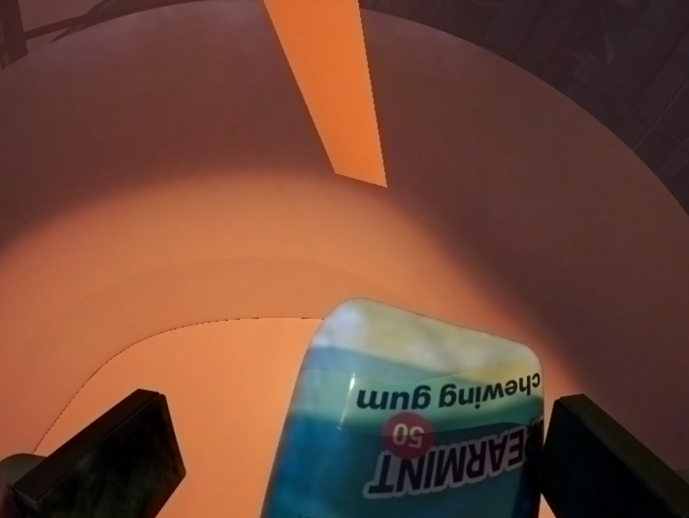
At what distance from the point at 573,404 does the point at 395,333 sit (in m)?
0.037

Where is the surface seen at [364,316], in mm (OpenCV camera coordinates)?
(4, 11, 65)

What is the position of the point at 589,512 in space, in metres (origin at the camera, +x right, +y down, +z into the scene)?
(0.037, 0.039, 0.033)

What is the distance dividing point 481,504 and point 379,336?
3.7cm

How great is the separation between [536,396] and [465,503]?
0.092 feet

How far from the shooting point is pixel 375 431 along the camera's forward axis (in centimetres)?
5.1

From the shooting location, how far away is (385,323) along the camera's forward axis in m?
0.065

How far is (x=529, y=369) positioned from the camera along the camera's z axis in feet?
0.206

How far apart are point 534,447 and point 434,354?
2.9 centimetres

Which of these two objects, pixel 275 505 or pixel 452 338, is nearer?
pixel 275 505

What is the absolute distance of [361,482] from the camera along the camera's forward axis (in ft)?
0.152

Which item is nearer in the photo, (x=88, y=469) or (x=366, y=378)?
(x=88, y=469)

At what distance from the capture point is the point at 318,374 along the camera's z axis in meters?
0.057

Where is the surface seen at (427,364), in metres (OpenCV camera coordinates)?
(0.015, 0.019, 0.060)

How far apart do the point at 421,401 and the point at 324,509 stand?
0.99 inches

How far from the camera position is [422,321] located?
68 millimetres

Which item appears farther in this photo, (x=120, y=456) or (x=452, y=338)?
(x=452, y=338)

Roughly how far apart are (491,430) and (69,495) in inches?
2.80

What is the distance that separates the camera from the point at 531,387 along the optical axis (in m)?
0.061

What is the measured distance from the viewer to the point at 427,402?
0.056m

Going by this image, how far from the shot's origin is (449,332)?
0.217 feet
